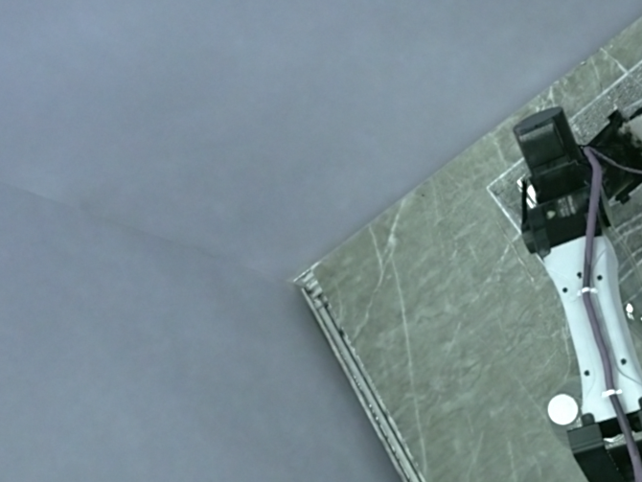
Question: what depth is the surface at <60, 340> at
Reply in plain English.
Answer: Around 828 millimeters.

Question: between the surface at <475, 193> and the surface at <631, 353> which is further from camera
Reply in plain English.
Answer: The surface at <475, 193> is the farther one.

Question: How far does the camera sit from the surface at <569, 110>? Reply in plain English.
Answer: 1199 millimeters.

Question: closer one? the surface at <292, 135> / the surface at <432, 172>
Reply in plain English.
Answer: I'd say the surface at <292, 135>.

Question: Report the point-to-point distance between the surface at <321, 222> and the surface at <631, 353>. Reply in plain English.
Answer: Best guess: 615 millimeters.

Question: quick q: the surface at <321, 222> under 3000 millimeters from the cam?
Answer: yep

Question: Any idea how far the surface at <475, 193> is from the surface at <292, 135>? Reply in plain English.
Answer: It's about 307 millimeters.

